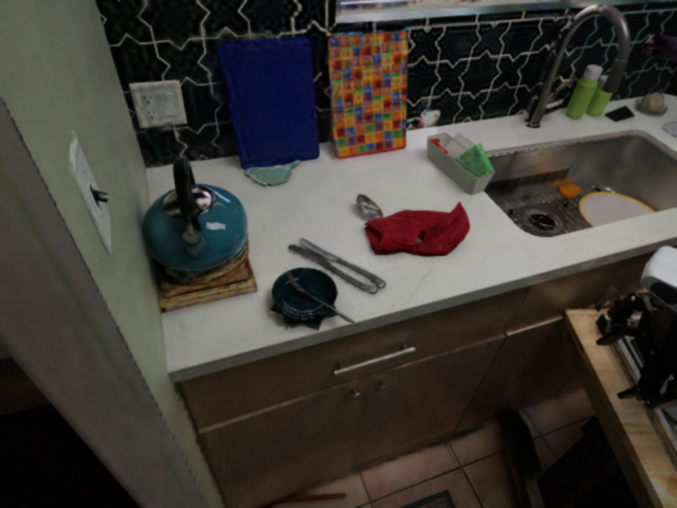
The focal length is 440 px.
From where the picture was taken, the wooden board at (229, 289) is about 0.90 meters away.
A string stretched from the wooden board at (229, 289) to point (127, 266) would measure 0.29 meters.
A string stretched from the blue board at (282, 108) to the cabinet door at (245, 459) would measure 0.92 meters.
The blue kettle at (171, 248) appears at a camera distance of 0.82 meters.
